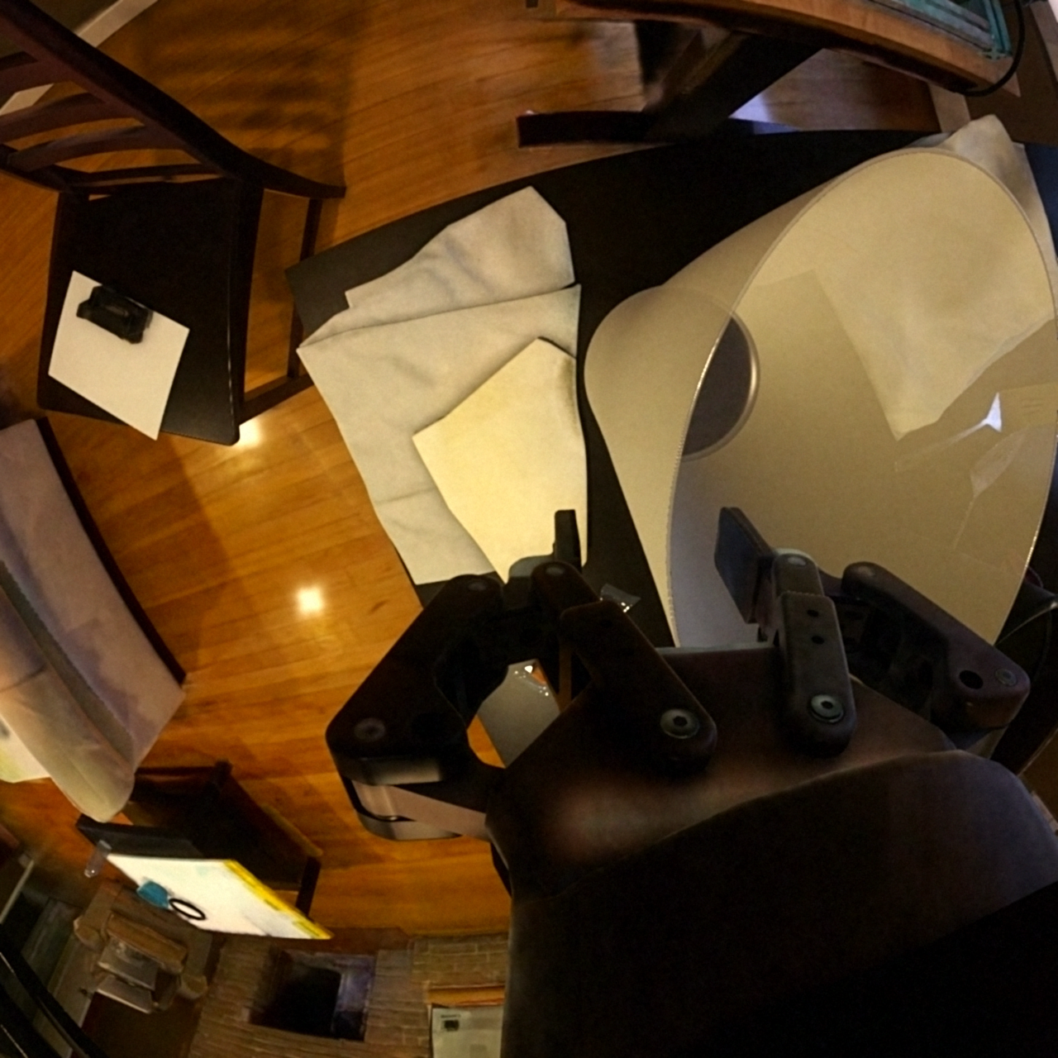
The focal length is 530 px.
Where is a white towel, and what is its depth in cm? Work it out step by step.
Pixel: (439, 363)
Edge pixels: (359, 471), (576, 365)
Span in the image = sqrt((576 - 359)^2 + (471 - 365)^2) = 242 px
Actual span ≈ 20.4 cm
Depth = focal length * actual span / span in the image = 530 * 20.4 / 242 = 44.7 cm
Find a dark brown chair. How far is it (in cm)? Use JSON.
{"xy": [194, 240], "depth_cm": 61.2}
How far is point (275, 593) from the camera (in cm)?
140.6
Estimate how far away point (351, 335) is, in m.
0.392
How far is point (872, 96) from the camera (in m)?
0.838
